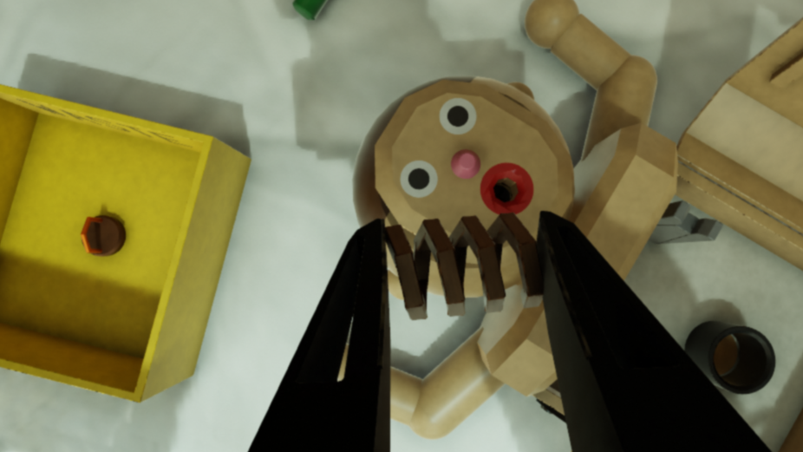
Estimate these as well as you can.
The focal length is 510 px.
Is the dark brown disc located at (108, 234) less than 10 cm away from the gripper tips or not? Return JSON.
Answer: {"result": false}
